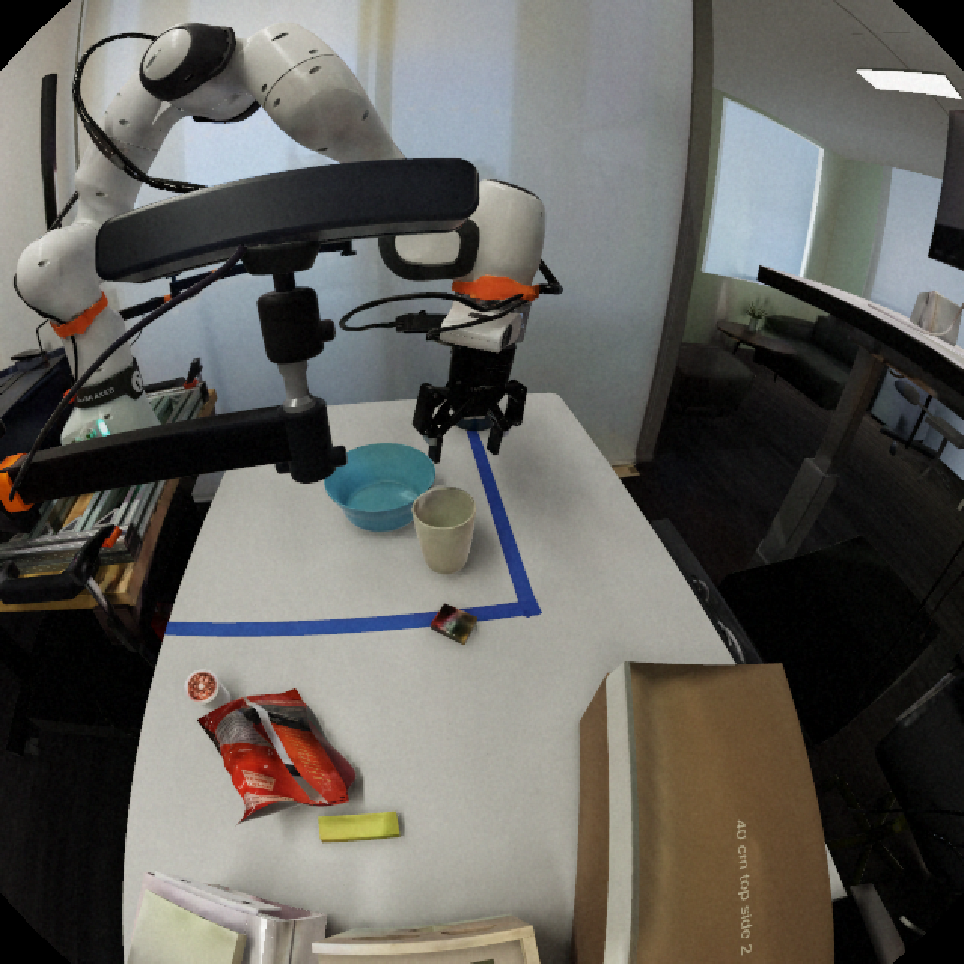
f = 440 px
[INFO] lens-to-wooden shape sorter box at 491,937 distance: 6.4 inches.
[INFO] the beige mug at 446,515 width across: 2.8 inches.
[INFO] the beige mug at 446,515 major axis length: 4.7 inches.
